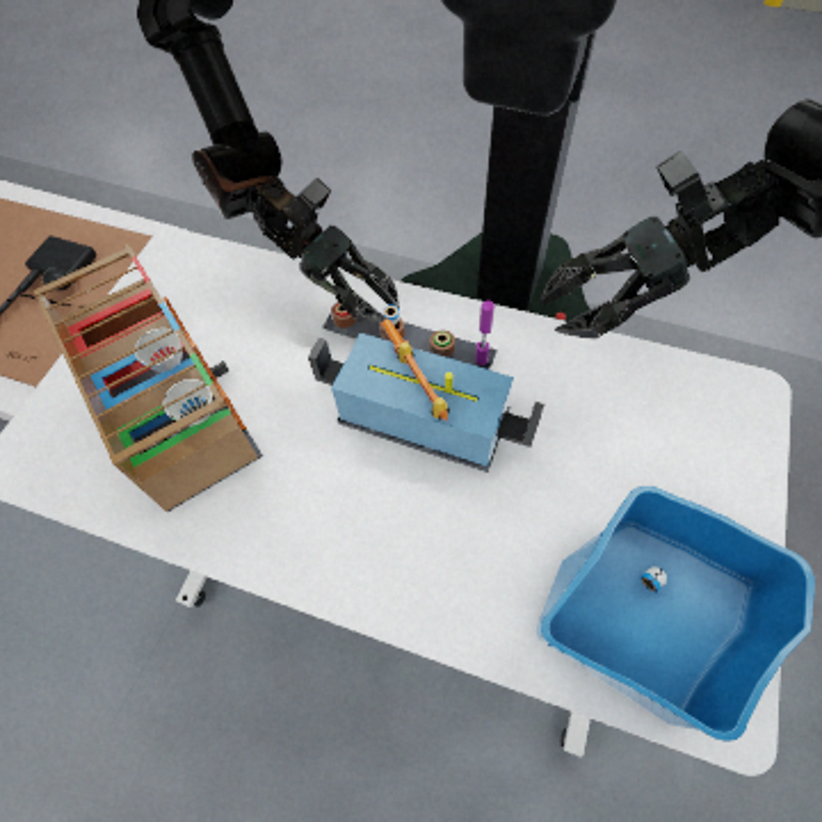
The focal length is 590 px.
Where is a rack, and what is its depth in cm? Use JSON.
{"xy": [163, 453], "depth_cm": 81.2}
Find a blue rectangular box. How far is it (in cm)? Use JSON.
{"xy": [414, 418], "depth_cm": 84.0}
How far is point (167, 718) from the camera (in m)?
1.458
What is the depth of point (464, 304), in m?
1.059
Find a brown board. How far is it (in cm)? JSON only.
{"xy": [106, 245], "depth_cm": 212.1}
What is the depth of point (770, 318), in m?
1.979
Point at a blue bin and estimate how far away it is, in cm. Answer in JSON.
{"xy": [738, 629], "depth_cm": 76.4}
